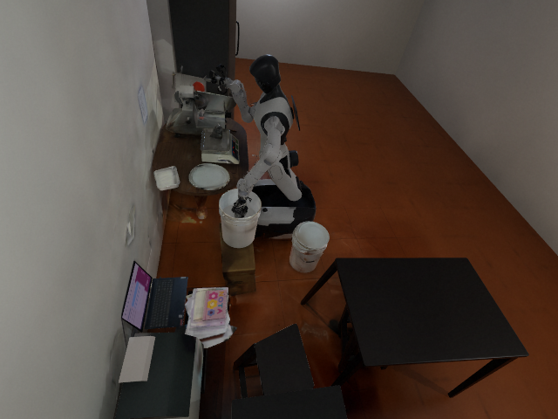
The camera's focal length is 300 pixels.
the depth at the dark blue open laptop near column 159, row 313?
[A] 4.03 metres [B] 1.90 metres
[B]

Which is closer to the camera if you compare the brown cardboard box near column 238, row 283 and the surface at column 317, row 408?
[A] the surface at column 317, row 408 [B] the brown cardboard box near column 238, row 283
[A]

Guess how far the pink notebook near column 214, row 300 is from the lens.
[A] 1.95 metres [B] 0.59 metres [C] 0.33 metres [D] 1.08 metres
[A]

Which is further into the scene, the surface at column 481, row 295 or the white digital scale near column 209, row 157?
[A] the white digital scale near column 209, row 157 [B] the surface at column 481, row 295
[A]

